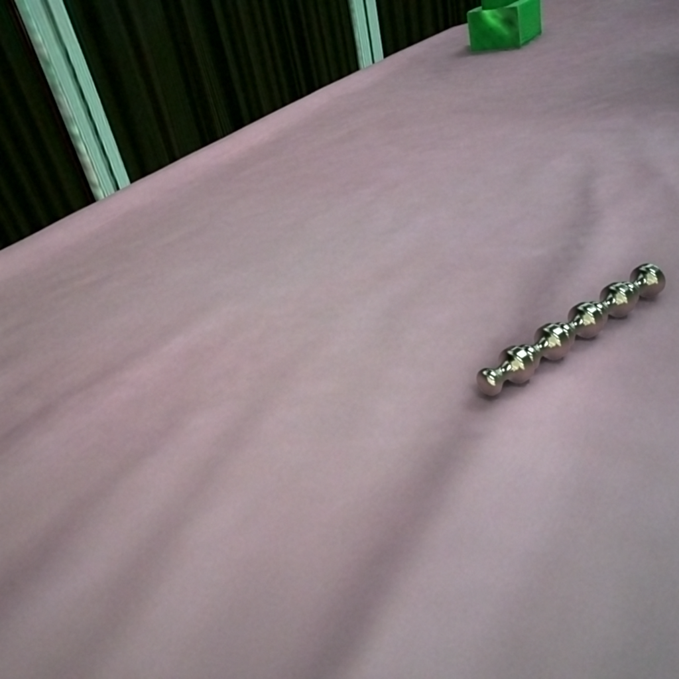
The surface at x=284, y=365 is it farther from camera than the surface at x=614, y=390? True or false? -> true
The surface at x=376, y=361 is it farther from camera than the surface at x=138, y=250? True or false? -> false
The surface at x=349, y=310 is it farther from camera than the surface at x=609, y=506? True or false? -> true
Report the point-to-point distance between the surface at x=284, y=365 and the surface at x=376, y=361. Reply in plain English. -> The surface at x=284, y=365 and the surface at x=376, y=361 sit about 3.4 cm from each other.
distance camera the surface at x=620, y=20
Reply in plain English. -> The distance between the lens and the surface at x=620, y=20 is 63.8 cm.
